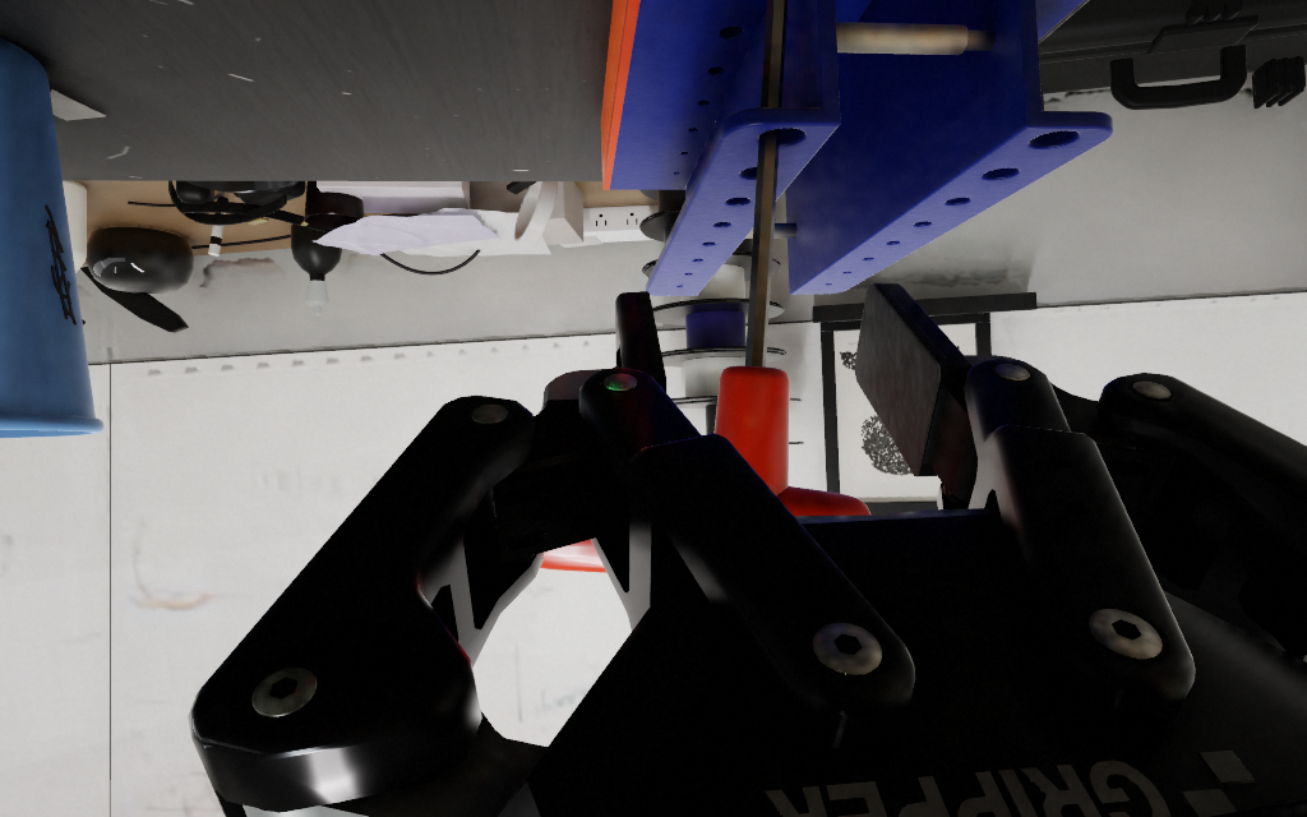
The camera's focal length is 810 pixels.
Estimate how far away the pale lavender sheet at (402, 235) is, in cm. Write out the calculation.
Real span ≈ 23.4 cm
Edge pixels: (324, 235), (499, 235)
Apparent span = 499 - 324 = 175 px
Distance = focal length × real span / apparent span = 810 × 23.4 / 175 = 108.3 cm
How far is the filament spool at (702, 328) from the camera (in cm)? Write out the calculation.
Real span ≈ 6.8 cm
Edge pixels: (700, 301), (704, 350)
Apparent span = √((704 - 700)² + (350 - 301)²) = 49 px
Distance = focal length × real span / apparent span = 810 × 6.8 / 49 = 112.4 cm
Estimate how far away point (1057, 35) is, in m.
1.082
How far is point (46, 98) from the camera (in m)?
0.291
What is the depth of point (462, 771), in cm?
7.3
